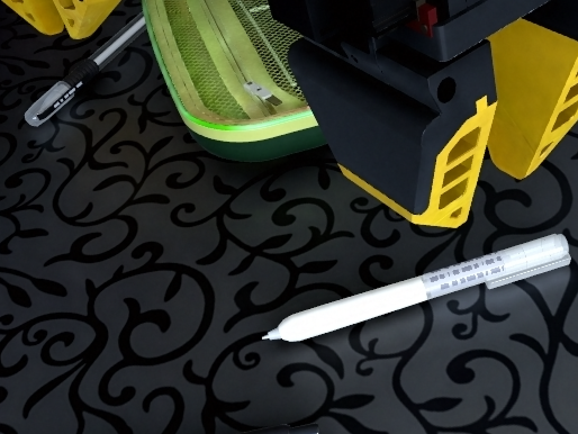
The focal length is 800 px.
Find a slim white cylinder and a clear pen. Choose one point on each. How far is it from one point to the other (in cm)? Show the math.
Slim white cylinder: pixel (370, 305), depth ~ 34.1 cm
Clear pen: pixel (77, 80), depth ~ 51.0 cm
Gap across the image ~ 24.5 cm
Depth gap = 51.0 - 34.1 = 16.9 cm
Total distance = sqrt(gap across the image**2 + depth gap**2) = sqrt(24.5**2 + 16.9**2) = 29.8 cm
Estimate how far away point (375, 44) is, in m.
0.192
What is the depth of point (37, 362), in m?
0.360
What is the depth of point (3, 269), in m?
0.407
